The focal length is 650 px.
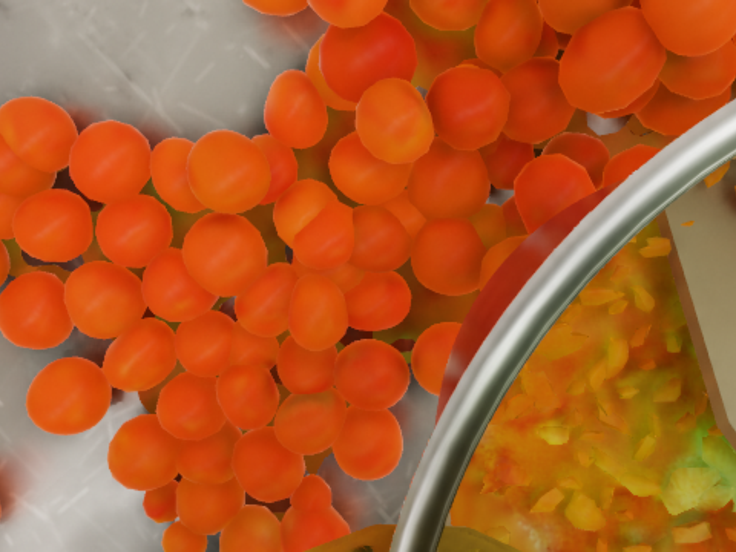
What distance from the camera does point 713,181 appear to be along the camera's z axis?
0.121 m

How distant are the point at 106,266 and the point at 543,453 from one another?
0.189 metres

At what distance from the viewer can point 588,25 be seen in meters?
0.193

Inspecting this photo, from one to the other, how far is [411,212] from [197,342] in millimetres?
96

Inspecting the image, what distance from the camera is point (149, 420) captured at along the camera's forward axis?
10.50 inches

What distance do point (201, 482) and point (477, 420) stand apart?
222 millimetres

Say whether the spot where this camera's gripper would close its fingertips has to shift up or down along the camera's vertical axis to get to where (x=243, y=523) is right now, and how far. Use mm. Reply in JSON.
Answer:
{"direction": "down", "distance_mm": 62}

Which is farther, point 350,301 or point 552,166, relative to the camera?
point 350,301

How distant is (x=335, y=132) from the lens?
0.859 ft

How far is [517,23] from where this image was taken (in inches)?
8.67

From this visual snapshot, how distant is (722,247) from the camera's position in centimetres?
12.0

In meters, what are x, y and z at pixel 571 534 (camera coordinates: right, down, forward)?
(0.044, 0.056, 0.139)

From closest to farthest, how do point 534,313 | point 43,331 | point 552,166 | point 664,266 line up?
point 534,313, point 664,266, point 552,166, point 43,331

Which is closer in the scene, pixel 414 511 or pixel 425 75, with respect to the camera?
pixel 414 511

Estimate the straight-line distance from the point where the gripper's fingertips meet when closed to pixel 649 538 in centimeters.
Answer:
7.3

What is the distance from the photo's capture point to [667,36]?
18.0 cm

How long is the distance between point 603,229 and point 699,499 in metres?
0.091

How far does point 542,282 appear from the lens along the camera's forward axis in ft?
0.214

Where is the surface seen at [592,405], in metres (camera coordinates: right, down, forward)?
(0.048, 0.027, 0.135)

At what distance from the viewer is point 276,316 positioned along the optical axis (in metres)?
0.247

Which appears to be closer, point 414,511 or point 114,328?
point 414,511

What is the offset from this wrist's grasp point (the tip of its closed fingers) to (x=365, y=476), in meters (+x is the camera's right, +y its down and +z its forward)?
(-0.008, 0.040, 0.168)

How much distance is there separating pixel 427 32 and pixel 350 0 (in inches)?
2.76

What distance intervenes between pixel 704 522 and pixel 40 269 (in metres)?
0.259

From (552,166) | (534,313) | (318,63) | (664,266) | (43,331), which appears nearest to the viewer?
(534,313)

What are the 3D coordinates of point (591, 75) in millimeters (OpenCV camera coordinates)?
(66, -59, 190)

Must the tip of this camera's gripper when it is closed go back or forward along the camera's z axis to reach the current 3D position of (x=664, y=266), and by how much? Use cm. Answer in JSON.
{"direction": "forward", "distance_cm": 3.8}
